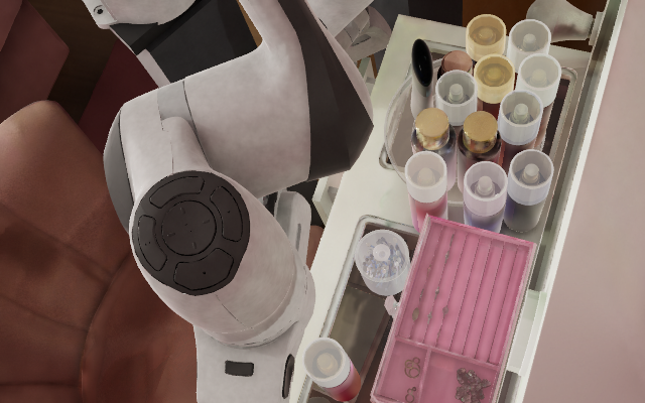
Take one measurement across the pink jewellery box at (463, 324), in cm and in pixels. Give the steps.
Real span ≈ 15.4 cm
Endpoints: (385, 304), (511, 337)
Span in pixels = √((511 - 385)² + (337 - 304)²) = 130 px
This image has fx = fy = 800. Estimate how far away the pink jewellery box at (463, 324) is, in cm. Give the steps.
Distance from the camera = focal length × real span / span in pixels = 800 × 15.4 / 130 = 94.8 cm
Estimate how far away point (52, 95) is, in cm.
218.9
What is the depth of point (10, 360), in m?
1.35
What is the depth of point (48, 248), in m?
1.39
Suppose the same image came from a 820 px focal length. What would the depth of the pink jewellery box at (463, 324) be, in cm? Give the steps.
Distance from the camera = focal length × real span / span in pixels = 820 × 15.4 / 130 = 97.1 cm
